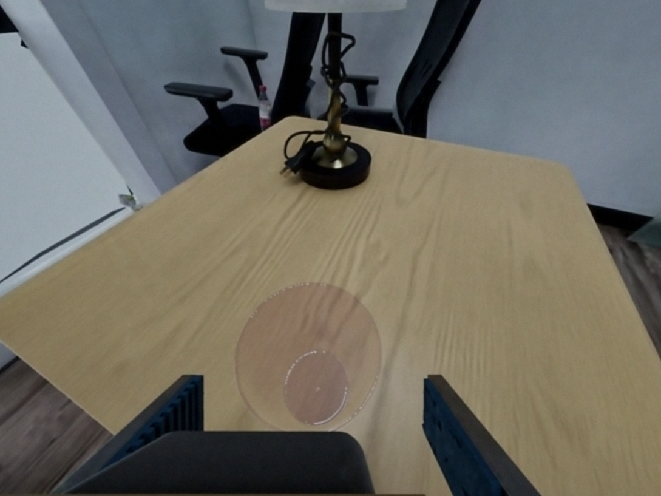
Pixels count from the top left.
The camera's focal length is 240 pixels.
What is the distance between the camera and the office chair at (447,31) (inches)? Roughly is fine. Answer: ~34 in
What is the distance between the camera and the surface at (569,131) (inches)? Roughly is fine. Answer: ~45 in
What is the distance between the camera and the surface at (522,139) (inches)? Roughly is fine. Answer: ~49 in
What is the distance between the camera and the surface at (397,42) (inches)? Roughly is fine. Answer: ~46 in
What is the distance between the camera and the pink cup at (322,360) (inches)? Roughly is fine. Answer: ~8 in
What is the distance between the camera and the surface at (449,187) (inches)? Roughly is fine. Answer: ~15 in
